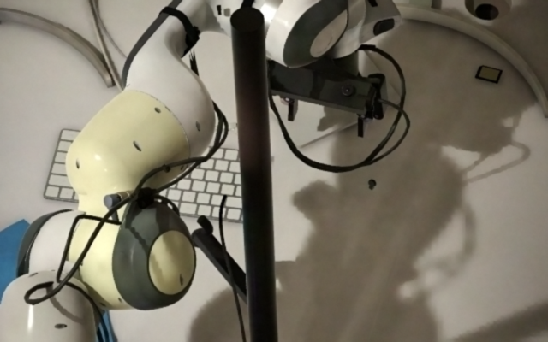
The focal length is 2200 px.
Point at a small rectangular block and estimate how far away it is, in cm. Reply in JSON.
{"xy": [494, 73], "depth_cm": 295.6}
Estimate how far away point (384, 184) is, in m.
2.841
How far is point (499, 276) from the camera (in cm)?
274.5
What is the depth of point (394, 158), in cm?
286.8
